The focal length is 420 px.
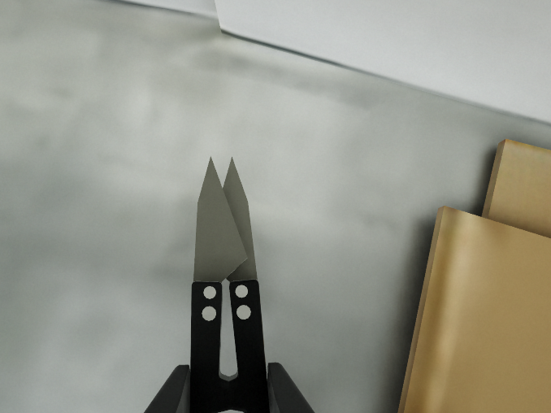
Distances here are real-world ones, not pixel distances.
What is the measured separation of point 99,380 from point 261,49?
0.529 ft

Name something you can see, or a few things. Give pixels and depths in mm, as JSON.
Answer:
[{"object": "black thread snips", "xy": [227, 241], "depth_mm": 110}]

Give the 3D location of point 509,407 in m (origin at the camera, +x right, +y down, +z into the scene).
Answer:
(0.083, 0.072, 0.158)

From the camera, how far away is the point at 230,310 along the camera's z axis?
0.172 m

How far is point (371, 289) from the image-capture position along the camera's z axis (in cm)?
17.8

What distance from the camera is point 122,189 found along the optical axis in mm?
179

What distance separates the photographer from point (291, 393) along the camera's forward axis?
0.285 ft

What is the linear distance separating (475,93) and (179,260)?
0.467 feet

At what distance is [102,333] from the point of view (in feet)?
0.543

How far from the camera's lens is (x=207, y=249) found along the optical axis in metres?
0.109

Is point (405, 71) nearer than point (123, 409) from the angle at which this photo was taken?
No

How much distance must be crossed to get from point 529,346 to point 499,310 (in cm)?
1.6

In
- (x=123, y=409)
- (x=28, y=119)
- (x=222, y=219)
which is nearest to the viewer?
(x=222, y=219)

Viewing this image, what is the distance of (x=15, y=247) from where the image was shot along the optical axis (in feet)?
0.556

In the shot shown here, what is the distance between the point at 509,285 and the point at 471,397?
0.143 ft

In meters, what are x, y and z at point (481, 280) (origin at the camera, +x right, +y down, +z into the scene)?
(0.077, 0.028, 0.167)

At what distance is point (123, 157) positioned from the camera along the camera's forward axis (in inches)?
7.16

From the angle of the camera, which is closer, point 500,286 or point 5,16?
point 500,286
